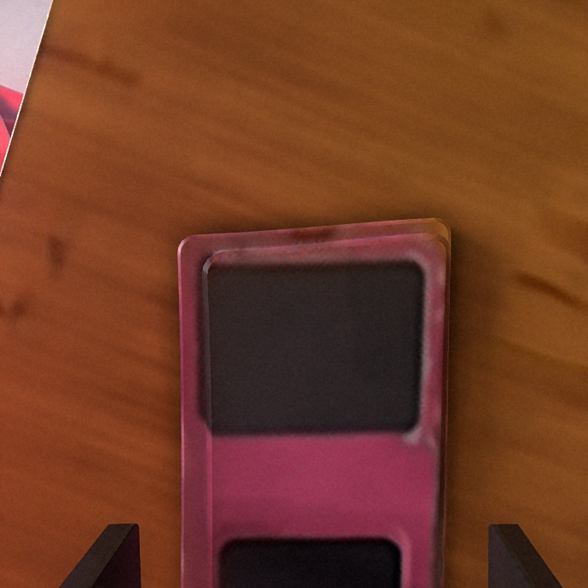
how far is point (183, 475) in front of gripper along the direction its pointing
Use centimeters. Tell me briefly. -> 0.6 centimeters more.
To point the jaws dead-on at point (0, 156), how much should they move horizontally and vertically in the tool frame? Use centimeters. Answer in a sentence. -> It's 22.0 centimeters left and 13.7 centimeters up.
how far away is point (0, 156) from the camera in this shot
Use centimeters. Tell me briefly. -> Around 28.8 centimeters.
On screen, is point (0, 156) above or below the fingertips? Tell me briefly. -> In the camera image, point (0, 156) is above the fingertips.
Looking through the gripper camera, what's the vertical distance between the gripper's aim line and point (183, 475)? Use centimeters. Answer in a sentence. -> It's 1.1 centimeters up.
